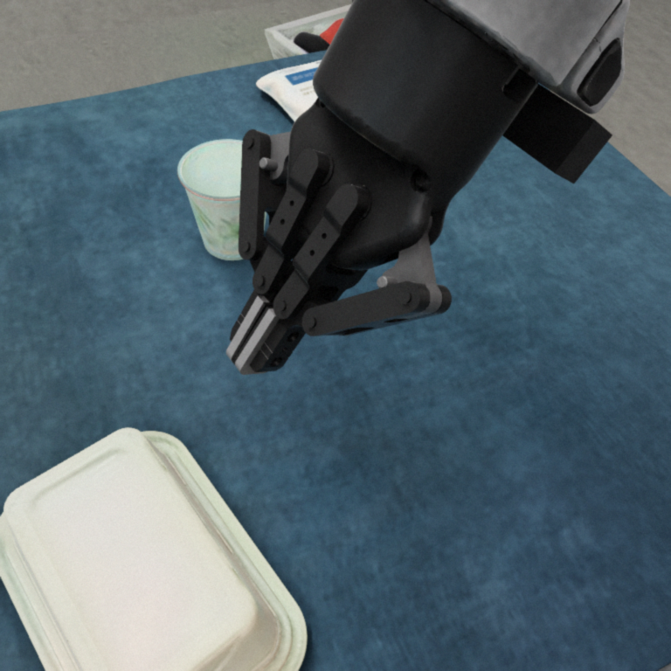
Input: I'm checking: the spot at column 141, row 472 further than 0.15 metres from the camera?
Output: Yes.
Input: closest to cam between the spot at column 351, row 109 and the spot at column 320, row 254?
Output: The spot at column 351, row 109.
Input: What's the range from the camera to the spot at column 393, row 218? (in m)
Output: 0.237 metres.
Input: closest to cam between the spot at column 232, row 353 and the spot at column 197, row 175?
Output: The spot at column 232, row 353.
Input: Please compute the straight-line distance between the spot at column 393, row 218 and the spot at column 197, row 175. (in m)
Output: 0.335 metres.
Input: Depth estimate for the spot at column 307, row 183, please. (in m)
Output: 0.253 metres.
